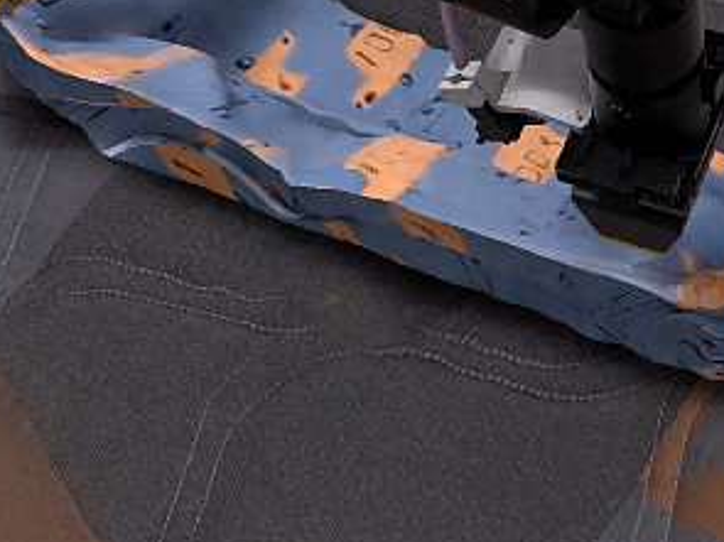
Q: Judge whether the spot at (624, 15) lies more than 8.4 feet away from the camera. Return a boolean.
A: False
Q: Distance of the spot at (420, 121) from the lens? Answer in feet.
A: 5
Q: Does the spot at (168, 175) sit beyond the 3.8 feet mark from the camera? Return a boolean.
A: True
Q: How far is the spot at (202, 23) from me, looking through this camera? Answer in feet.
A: 5
